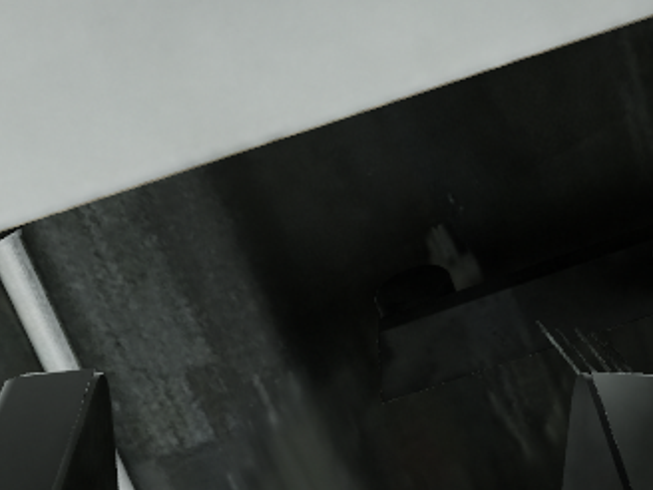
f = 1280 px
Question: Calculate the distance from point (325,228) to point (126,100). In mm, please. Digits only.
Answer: 940

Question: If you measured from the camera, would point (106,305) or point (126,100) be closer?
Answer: point (126,100)

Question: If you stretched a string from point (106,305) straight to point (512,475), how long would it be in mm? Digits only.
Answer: 452

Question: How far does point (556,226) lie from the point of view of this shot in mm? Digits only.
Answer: 1193

